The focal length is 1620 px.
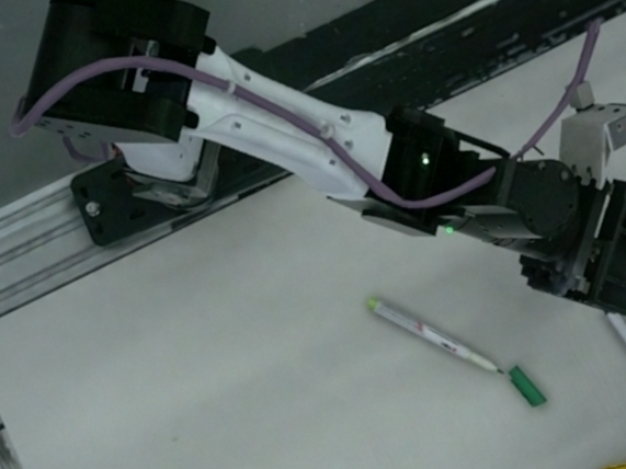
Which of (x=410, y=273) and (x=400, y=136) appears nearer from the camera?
(x=400, y=136)

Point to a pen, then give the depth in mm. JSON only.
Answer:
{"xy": [613, 318], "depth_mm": 1417}

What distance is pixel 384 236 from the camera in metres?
1.460

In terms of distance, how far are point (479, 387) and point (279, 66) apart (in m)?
0.343

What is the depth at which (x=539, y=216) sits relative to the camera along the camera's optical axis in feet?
3.798

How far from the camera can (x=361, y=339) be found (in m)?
1.448

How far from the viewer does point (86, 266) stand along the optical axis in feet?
4.851

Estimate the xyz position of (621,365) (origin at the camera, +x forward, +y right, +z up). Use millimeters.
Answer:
(1421, 272, -115)

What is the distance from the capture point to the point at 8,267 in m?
1.486

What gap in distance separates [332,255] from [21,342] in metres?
0.294

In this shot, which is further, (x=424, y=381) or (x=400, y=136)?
(x=424, y=381)

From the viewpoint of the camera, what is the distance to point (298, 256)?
4.806 feet

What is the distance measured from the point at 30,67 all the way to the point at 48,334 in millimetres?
247

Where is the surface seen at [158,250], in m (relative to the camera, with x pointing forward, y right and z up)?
(1.479, -0.141, -0.015)

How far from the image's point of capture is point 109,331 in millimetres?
1472

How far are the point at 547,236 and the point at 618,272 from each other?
0.143 metres

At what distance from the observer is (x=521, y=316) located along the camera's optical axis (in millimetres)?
1436
